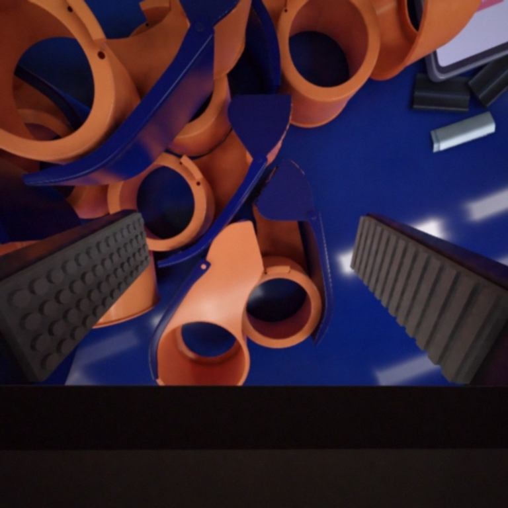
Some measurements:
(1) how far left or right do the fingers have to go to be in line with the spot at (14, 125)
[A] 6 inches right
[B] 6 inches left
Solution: B
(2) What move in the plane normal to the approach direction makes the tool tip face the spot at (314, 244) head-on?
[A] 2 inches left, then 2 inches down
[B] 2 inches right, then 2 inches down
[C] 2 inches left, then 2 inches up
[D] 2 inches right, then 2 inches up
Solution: B
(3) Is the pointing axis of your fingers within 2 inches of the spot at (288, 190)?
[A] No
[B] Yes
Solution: B
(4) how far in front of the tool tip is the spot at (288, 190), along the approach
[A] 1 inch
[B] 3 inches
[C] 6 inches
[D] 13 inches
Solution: B
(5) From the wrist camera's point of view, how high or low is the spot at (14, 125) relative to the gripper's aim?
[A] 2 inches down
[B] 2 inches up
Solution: B
